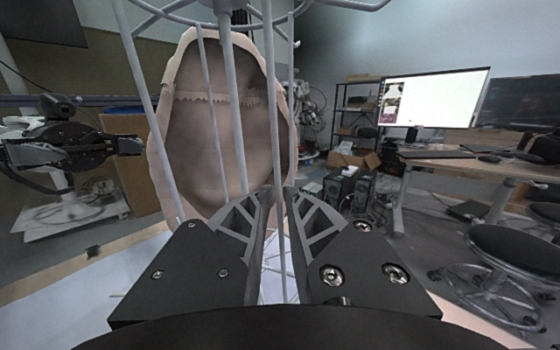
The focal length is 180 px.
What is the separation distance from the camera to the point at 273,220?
0.28 metres

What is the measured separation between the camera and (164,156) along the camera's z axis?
0.321ft

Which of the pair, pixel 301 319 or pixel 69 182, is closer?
pixel 301 319

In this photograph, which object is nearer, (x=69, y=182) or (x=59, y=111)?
(x=59, y=111)

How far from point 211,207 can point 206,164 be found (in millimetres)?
94

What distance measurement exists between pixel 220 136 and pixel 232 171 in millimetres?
52

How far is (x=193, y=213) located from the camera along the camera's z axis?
0.772ft

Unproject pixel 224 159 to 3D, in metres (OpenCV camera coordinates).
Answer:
(-0.069, -0.019, 0.229)

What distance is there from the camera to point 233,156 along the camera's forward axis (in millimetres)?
244

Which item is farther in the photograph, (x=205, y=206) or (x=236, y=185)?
(x=205, y=206)

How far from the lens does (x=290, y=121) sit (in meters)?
0.15

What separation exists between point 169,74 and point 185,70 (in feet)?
0.09

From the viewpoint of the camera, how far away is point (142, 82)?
0.274 ft

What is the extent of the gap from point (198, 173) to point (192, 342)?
0.800 feet

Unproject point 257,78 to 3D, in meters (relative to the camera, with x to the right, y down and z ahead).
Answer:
(-0.027, -0.118, 0.226)

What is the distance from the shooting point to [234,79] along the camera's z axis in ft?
0.37

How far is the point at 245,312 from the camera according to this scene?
0.01 meters
